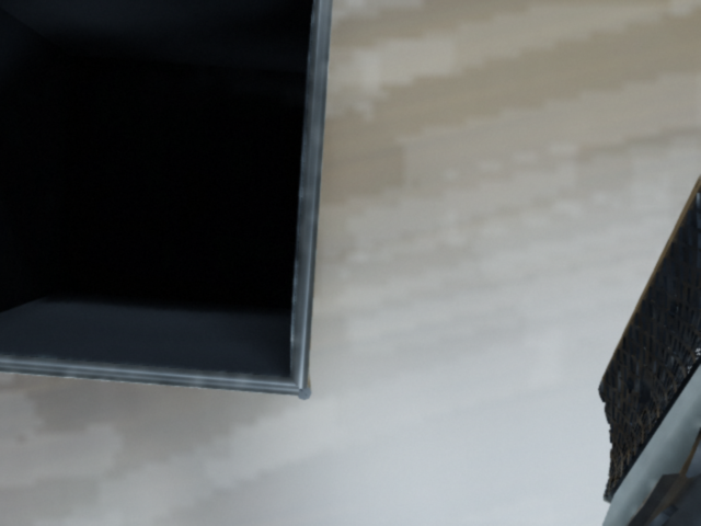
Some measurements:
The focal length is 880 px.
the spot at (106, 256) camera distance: 11.4 in
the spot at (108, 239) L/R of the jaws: left
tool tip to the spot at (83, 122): 6.7 in
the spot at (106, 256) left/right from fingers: left: 2.1 in
